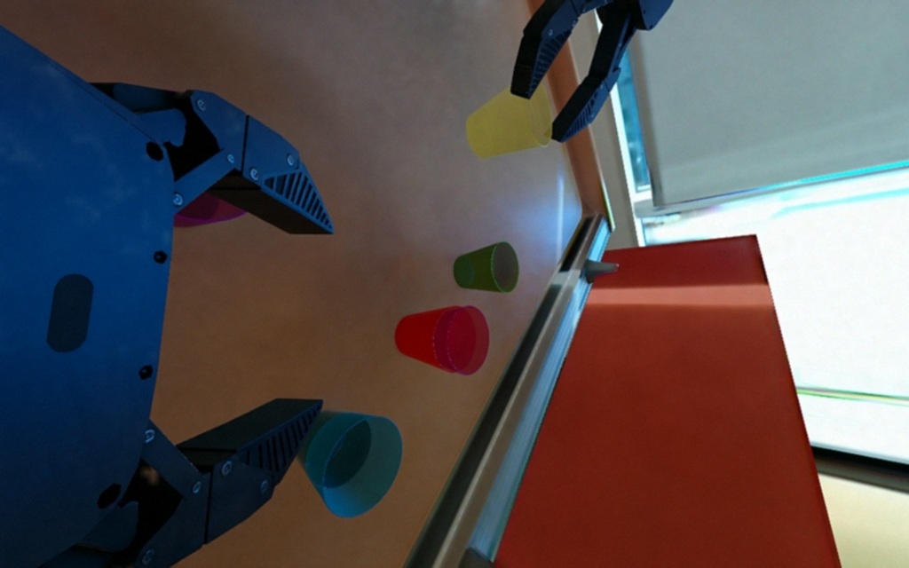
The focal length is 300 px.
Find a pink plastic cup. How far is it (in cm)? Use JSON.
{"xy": [466, 323], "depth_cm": 38.1}
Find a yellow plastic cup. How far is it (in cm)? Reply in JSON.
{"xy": [520, 132], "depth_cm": 32.2}
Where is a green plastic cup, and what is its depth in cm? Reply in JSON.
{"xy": [502, 274], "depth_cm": 48.6}
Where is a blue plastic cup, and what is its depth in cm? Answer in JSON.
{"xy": [351, 480], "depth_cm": 28.6}
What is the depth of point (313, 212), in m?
0.161
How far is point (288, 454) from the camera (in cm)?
13.9
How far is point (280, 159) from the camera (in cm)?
13.2
